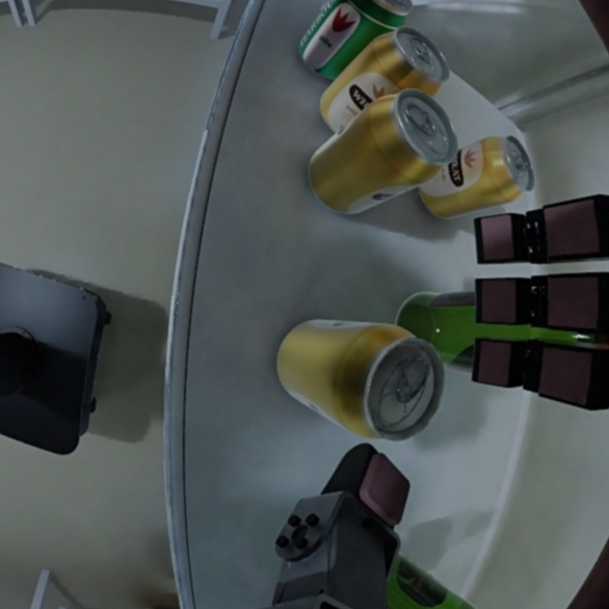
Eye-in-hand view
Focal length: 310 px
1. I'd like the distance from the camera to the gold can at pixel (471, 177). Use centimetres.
That's 23.8 centimetres.
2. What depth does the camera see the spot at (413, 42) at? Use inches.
Maybe 6.5 inches.
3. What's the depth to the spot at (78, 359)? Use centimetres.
Approximately 74.3 centimetres.
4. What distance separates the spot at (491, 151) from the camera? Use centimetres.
21.5 centimetres, roughly.
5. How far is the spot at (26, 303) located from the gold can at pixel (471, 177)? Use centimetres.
approx 106.8 centimetres
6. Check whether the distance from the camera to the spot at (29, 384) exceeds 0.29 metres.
Yes
